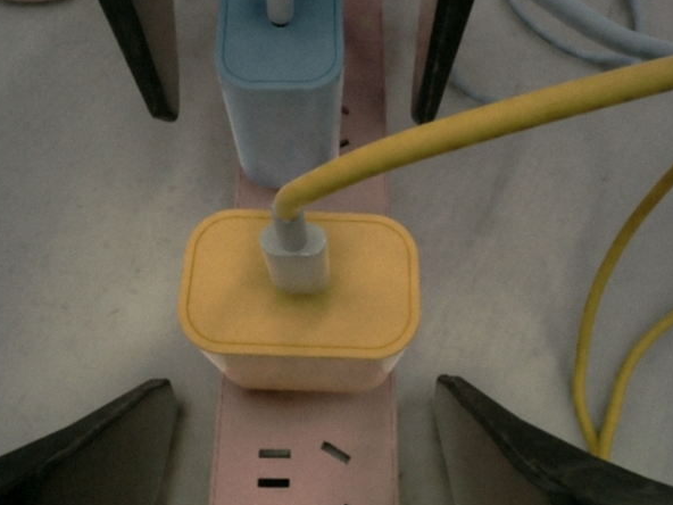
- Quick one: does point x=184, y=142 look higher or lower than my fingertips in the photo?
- Higher.
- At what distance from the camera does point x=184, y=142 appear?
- 18.6 cm.
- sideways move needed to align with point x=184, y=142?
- Left 4.2 cm.
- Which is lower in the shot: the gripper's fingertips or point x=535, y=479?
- Point x=535, y=479.
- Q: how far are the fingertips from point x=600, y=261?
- 10.6 cm.
